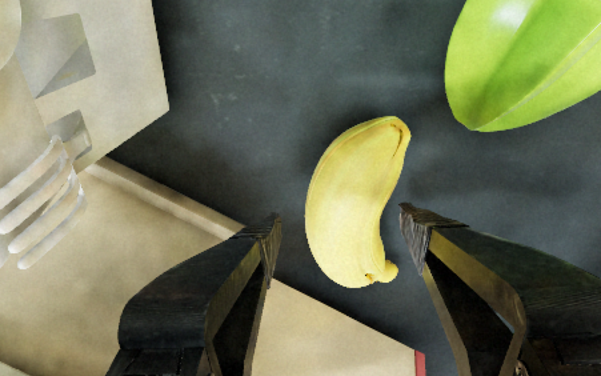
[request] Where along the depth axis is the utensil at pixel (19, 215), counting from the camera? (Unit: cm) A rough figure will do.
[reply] 8 cm.
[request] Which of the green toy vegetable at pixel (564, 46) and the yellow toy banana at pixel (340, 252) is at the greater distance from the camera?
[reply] The yellow toy banana.
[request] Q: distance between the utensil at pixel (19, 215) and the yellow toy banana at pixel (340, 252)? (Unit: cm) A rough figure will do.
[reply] 11 cm.
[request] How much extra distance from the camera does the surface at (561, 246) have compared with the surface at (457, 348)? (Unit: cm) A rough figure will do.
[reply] 4 cm.
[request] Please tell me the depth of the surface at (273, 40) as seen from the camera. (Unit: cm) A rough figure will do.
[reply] 13 cm.
